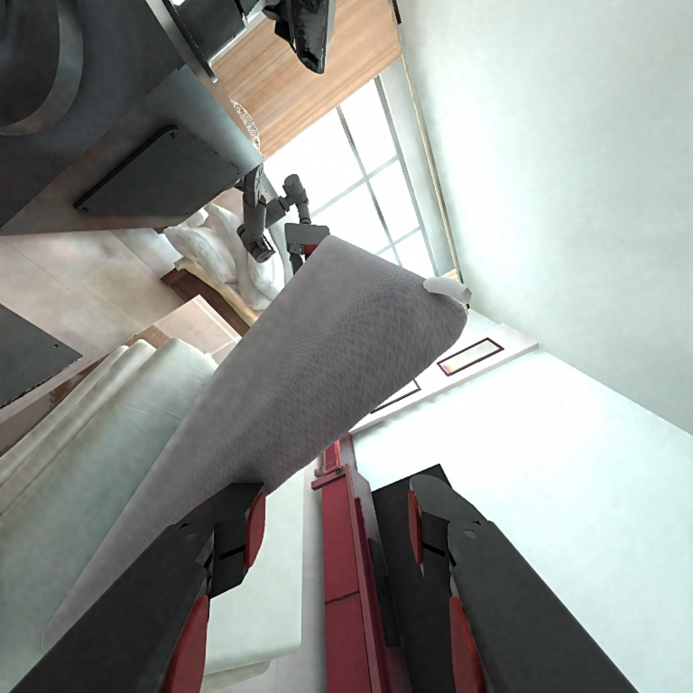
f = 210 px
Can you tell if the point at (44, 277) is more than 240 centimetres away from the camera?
no
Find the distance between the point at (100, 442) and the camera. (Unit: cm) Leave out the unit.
45.0
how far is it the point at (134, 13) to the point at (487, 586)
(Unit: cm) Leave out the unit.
39.1
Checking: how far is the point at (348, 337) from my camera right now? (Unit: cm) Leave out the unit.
12.7
